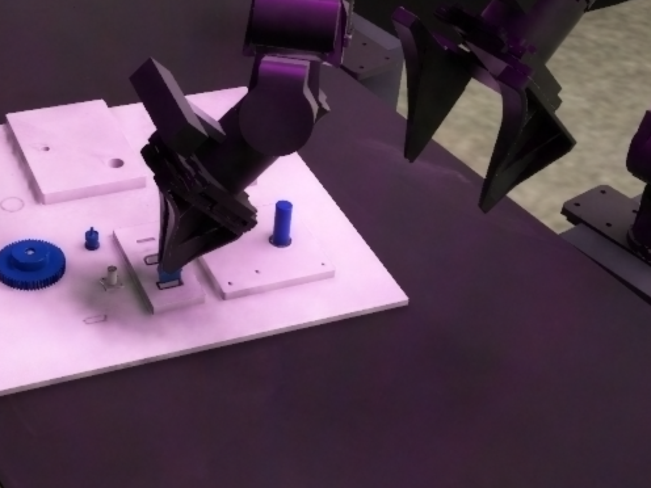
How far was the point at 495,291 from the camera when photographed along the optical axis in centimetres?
119.6

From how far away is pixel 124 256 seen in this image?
3.827 feet

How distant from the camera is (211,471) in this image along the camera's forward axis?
3.237ft

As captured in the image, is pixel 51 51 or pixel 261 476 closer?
pixel 261 476

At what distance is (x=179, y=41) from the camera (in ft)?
4.961

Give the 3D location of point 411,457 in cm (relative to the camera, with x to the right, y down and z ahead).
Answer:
(6.6, 16.5, 102.2)

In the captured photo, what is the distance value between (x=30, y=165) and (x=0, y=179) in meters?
0.033

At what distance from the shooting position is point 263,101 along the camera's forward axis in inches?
37.93

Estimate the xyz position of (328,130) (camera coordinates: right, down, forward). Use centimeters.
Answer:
(0.3, -12.1, 138.7)

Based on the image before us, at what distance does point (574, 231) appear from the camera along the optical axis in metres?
1.286

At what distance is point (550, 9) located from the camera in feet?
2.934

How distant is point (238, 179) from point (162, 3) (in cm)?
60.4

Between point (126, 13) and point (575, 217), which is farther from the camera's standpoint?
point (126, 13)

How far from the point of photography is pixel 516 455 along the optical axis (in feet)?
3.396

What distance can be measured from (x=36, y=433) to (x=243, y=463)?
6.40 inches

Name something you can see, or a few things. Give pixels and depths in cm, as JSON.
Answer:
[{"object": "large blue gear", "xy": [46, 263], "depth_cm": 113.2}]

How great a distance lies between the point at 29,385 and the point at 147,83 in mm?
260

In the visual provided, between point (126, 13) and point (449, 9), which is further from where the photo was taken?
point (126, 13)
